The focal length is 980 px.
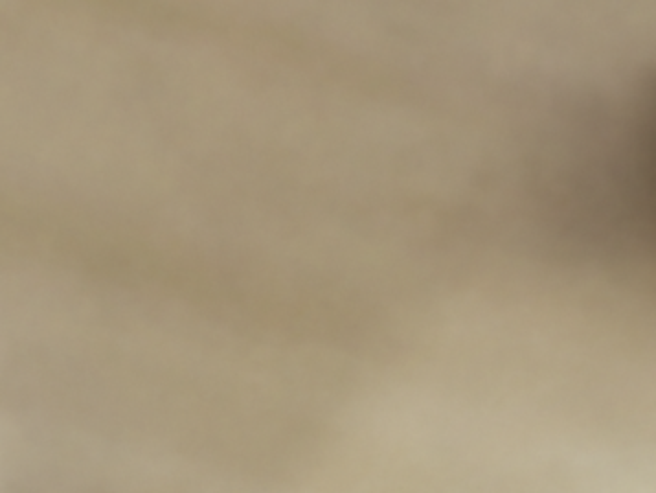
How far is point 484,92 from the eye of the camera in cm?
12.8

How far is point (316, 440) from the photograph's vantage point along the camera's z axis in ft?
0.453

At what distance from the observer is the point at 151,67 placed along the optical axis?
0.117 meters

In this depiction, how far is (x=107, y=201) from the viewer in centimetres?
12.1

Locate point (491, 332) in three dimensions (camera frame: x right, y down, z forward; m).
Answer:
(0.021, 0.012, 0.139)

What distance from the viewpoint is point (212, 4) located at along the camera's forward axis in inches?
4.61

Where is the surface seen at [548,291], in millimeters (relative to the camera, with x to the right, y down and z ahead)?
(28, 6, 139)

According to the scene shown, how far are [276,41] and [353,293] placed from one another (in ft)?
0.111

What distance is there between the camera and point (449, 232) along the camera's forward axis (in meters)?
0.133

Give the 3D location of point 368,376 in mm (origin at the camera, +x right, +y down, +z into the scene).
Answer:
(5, 18, 137)

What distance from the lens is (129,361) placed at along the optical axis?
0.420 ft

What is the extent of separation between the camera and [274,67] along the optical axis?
12.1 centimetres

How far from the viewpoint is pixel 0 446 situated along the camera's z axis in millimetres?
127
